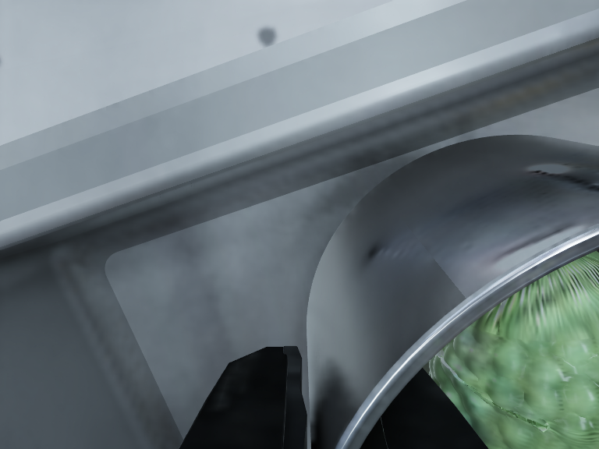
**Question:** how far is the silver pot at (526, 195) from the surface at (30, 429) in real life
[mm]
**Answer:** 125

**Question:** What distance separates the surface at (545, 47) from the camera, in mm?
**Answer:** 71

**Question:** The surface at (30, 429) or the silver pot at (526, 195), which one's closer?
**Answer:** silver pot at (526, 195)

